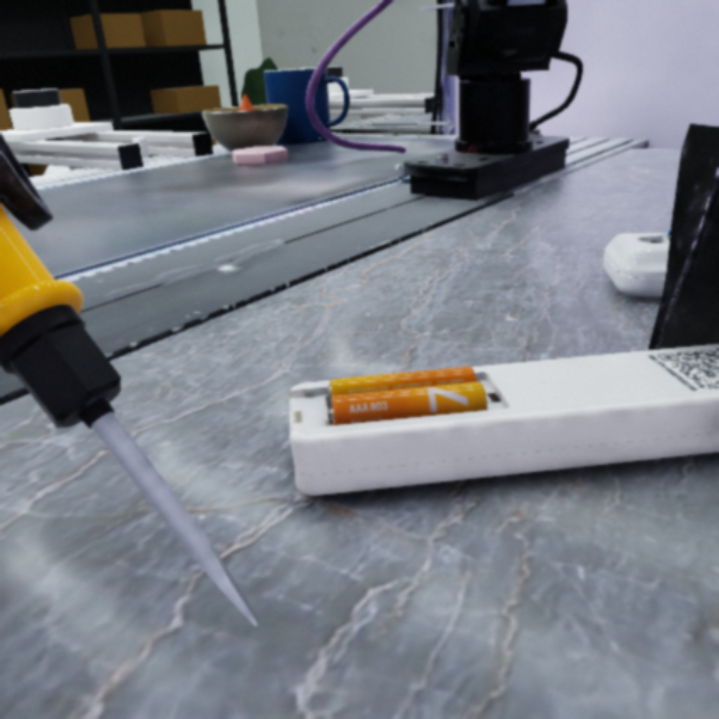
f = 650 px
(1) Checking: how far is the white remote control seen at [531, 416] from my camera right now?
a. 7.9 centimetres b. 17.8 centimetres c. 11.8 centimetres
Solution: b
(2) Estimate the camera's range to pixel [629, 643].
a. 23.1 centimetres b. 4.4 centimetres c. 7.6 centimetres d. 13.3 centimetres
Solution: d
(3) How much distance separates the camera from the bowl seen at [225, 127]?
a. 52.4 centimetres b. 135.0 centimetres c. 216.9 centimetres d. 84.1 centimetres
Solution: d
